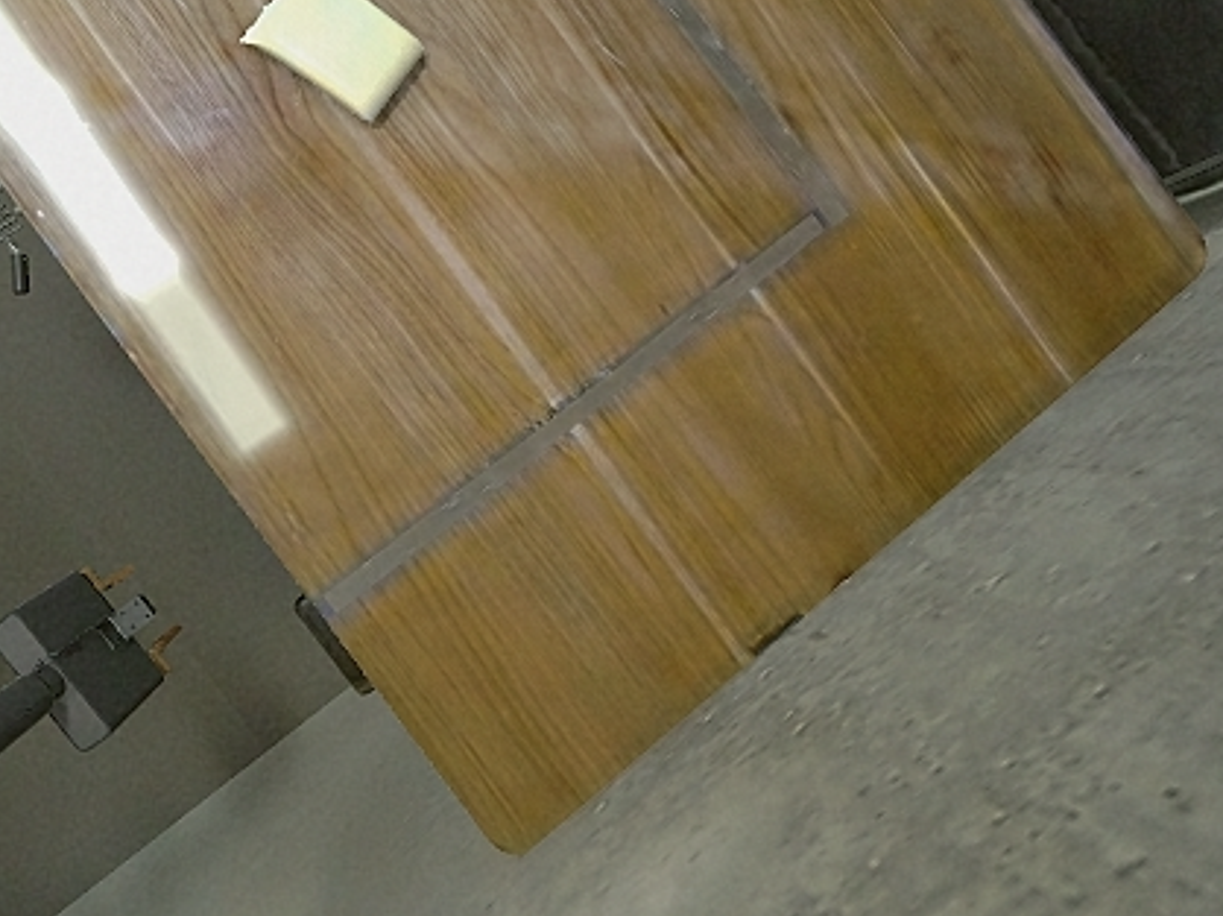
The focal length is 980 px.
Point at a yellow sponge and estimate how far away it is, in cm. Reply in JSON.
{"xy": [373, 62], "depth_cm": 69.3}
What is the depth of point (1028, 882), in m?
0.389
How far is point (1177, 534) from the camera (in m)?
0.524
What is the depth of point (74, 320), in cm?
149.4
